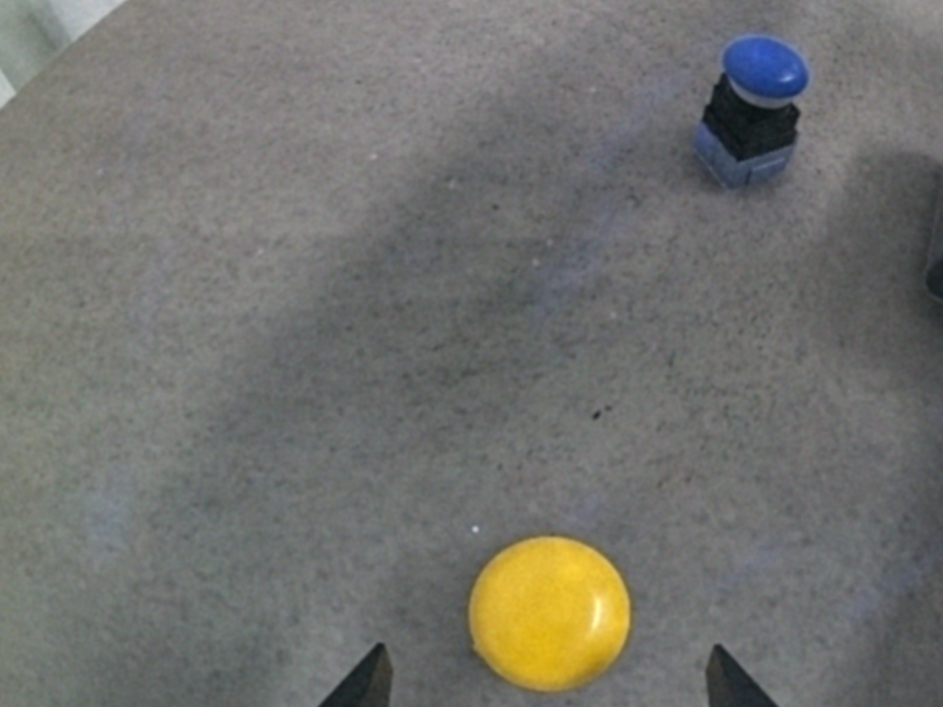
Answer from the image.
Q: Give me the side offset to point 22,334, measured from the fingertips.
A: 304 millimeters left
Q: Measure how far point 266,403 is from the gripper's fingertips.
A: 178 millimeters
Q: To aim at point 322,301, where should the TCP go, across and up or down?
A: 103 millimeters left / 19 millimeters up
